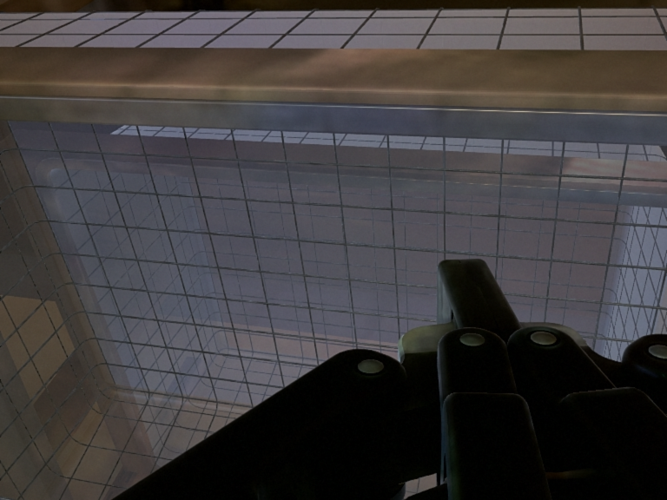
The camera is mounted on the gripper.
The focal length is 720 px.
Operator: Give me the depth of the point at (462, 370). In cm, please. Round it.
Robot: ~12 centimeters
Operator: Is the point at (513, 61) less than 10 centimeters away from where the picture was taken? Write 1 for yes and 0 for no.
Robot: 0
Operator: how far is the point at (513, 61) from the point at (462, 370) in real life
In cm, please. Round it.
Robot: ~15 centimeters
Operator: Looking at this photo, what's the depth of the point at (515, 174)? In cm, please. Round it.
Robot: ~44 centimeters
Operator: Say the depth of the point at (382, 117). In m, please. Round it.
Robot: ~0.23 meters
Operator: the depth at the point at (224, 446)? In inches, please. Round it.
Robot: ~4 inches
